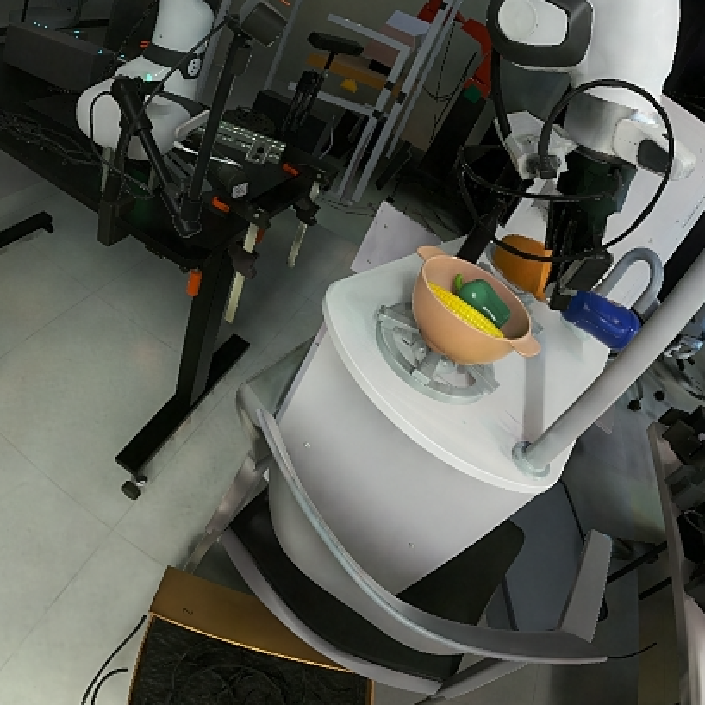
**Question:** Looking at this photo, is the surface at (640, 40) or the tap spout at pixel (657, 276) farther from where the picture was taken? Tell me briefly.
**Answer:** The tap spout at pixel (657, 276) is the farther one.

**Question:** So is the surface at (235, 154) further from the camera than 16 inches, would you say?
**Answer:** Yes.

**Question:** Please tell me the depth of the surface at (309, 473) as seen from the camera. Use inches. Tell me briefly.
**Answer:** 25.7 inches, roughly.

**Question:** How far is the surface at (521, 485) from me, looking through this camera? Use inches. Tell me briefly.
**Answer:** That's 15.4 inches.

